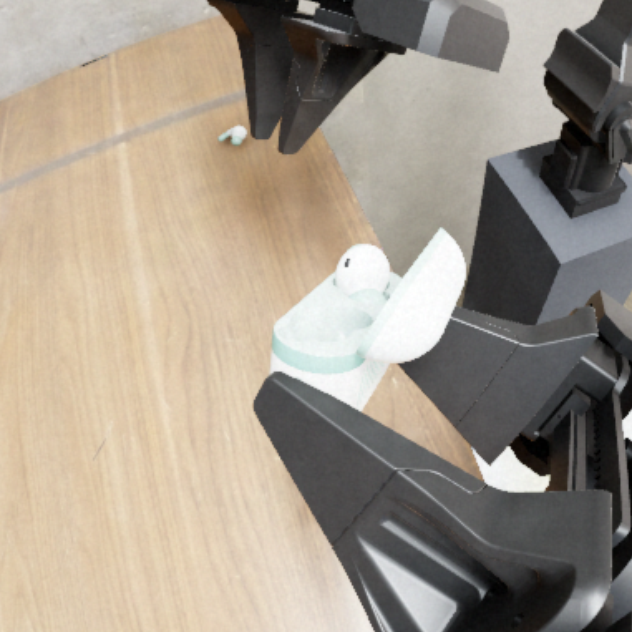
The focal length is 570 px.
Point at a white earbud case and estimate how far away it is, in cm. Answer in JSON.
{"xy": [372, 335], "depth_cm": 10.9}
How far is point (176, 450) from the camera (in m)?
0.437
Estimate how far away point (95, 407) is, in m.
0.473
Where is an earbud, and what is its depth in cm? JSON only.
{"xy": [360, 282], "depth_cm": 14.6}
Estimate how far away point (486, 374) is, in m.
0.164
